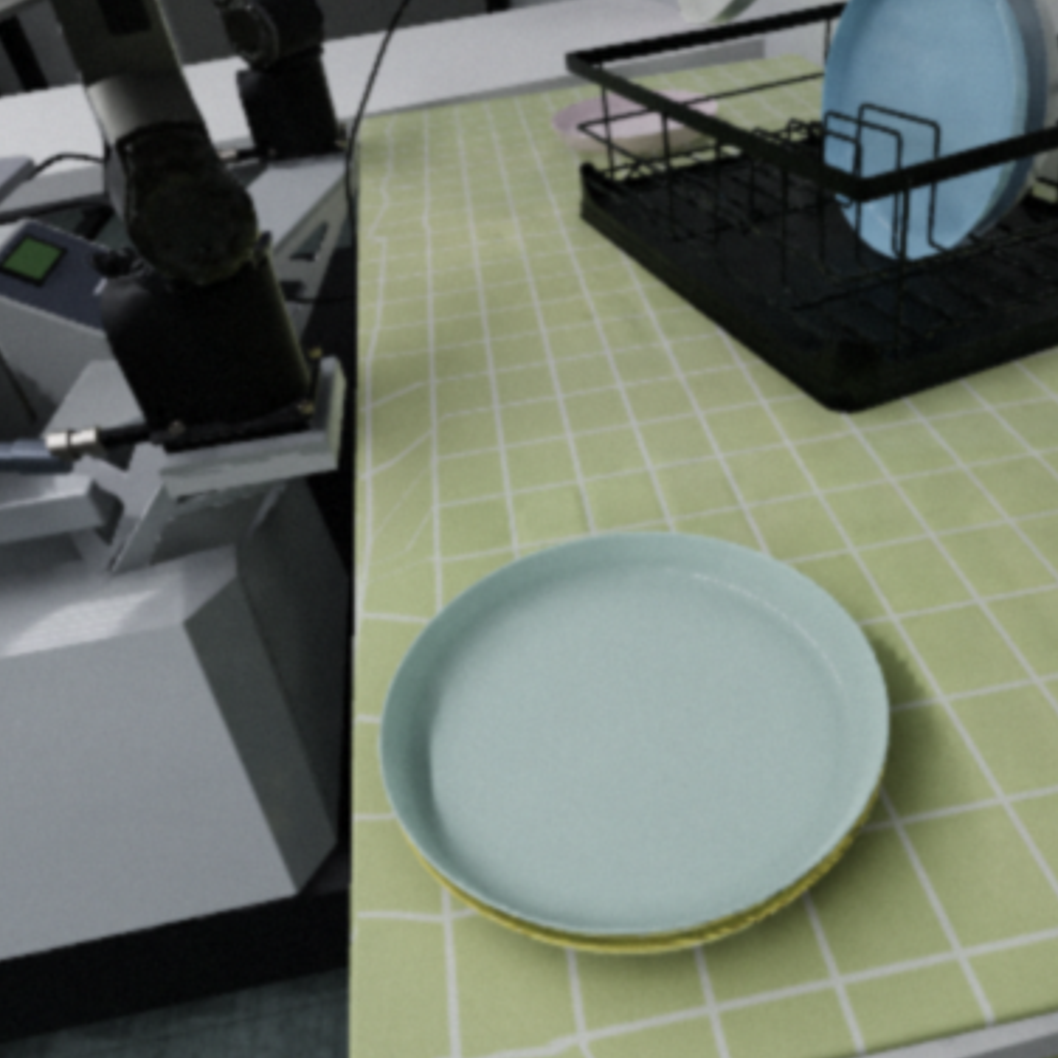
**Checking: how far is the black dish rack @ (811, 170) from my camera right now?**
46.7 cm

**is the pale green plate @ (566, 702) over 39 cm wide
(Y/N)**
N

